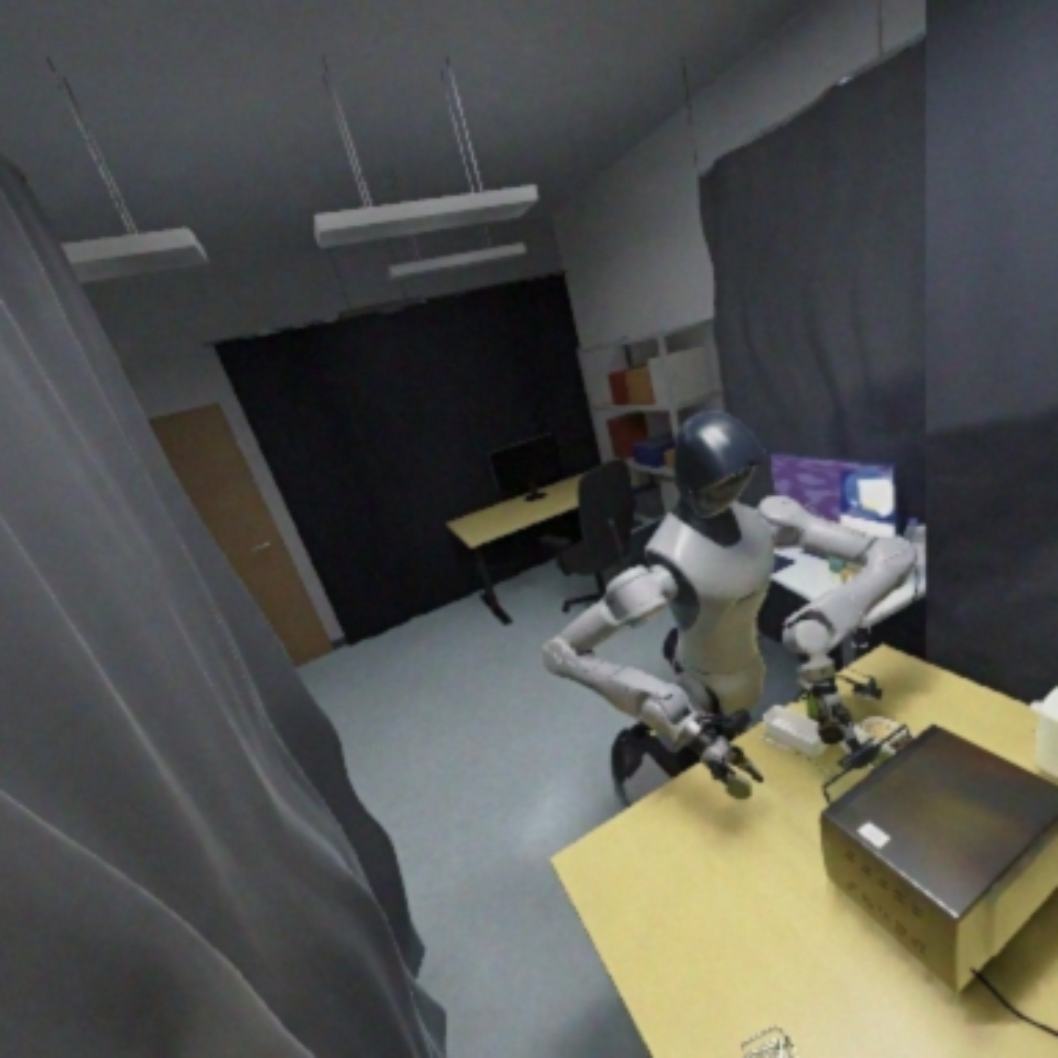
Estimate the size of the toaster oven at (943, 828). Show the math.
Real span ≈ 38.6 cm
Endpoints: (866, 914), (1005, 760)
Apparent span = √((1005 − 866)² + (914 − 760)²) = 207 px
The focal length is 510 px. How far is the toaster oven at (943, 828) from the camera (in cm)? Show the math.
Depth = focal length × real span / apparent span = 510 × 38.6 / 207 = 95.1 cm
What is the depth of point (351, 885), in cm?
107.5
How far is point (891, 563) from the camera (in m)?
1.232
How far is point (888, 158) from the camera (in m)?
1.573
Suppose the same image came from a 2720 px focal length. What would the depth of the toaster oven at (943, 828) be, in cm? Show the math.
Depth = focal length × real span / apparent span = 2720 × 38.6 / 207 = 507.2 cm
